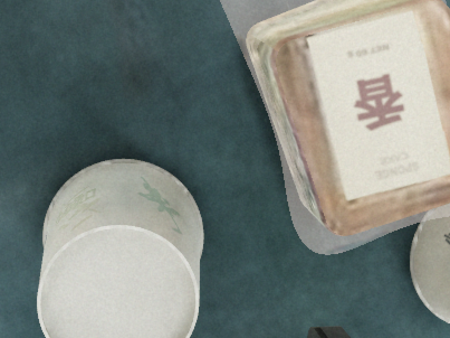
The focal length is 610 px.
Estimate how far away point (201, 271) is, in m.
0.28
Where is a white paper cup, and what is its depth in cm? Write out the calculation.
Position in the image: (150, 308)
Edge pixels: (42, 263), (199, 274)
Size in the image = sqrt((199 - 42)^2 + (274 - 263)^2) = 157 px
Actual size ≈ 5.1 cm
Depth = focal length * actual size / size in the image = 610 * 5.1 / 157 = 19.8 cm
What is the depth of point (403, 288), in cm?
29.1
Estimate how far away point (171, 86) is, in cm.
26.9
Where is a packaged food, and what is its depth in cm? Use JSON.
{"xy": [393, 88], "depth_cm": 24.0}
